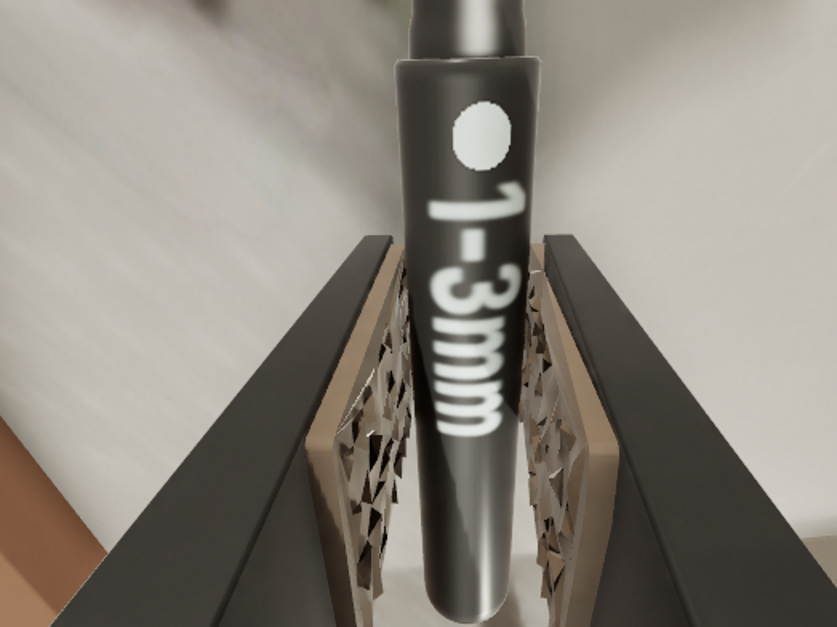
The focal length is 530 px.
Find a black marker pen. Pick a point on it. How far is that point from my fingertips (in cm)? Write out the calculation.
Where the fingertips would meet: at (467, 321), depth ≈ 8.0 cm
Black marker pen: at (453, 213), depth ≈ 5.8 cm
Ahead = object depth − fingertip depth = 5.8 − 8.0 = -2.2 cm
Right of the fingertips ≈ -0.3 cm
Down from the fingertips ≈ -1.0 cm
Straight-line distance = √(ahead² + right² + down²) = √((-2.2)² + (-0.3)² + (-1.0)²) = 2.4 cm
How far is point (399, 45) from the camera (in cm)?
8.3
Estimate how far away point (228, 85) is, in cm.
8.7
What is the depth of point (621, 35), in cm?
8.2
